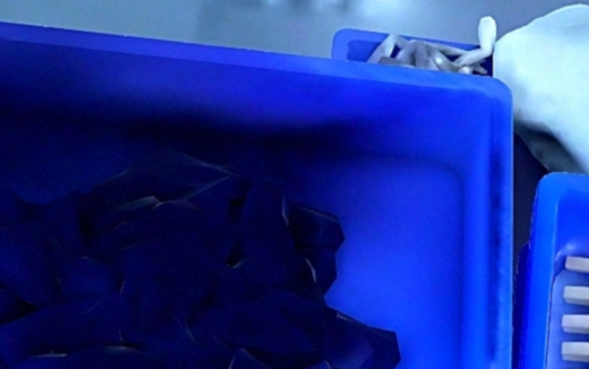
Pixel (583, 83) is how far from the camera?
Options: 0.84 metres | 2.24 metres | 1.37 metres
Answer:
2.24 metres
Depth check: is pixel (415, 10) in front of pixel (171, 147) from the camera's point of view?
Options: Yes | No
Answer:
No
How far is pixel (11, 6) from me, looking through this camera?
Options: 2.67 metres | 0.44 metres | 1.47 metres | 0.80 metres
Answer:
2.67 metres
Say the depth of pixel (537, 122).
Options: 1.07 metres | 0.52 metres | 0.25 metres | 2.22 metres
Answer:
2.22 metres
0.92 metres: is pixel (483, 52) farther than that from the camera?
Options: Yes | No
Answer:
Yes
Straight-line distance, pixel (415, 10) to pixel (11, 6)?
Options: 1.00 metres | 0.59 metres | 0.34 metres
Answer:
0.59 metres
